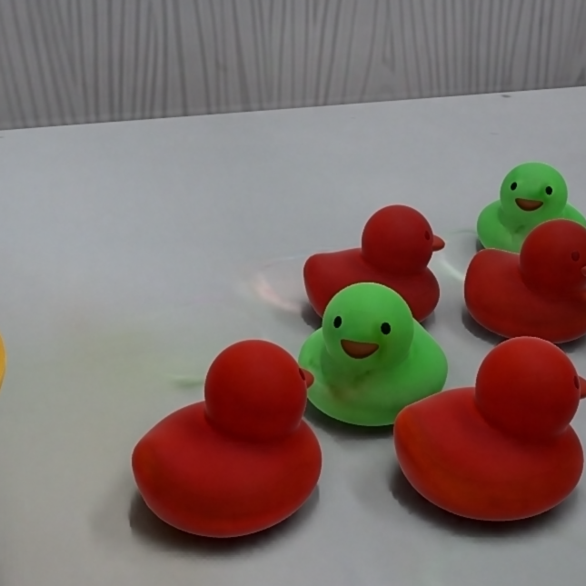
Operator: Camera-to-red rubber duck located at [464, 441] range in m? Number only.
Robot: 0.230
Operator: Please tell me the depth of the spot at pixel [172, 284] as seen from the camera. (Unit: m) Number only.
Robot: 0.365
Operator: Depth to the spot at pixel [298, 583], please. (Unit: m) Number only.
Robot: 0.212
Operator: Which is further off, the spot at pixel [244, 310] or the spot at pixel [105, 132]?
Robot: spot at pixel [105, 132]
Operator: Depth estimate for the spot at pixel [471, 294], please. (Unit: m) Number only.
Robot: 0.327
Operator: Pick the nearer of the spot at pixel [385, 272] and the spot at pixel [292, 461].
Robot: spot at pixel [292, 461]
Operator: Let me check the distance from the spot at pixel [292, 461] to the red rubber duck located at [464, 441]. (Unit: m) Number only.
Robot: 0.046
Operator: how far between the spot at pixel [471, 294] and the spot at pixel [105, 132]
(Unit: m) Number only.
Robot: 0.329
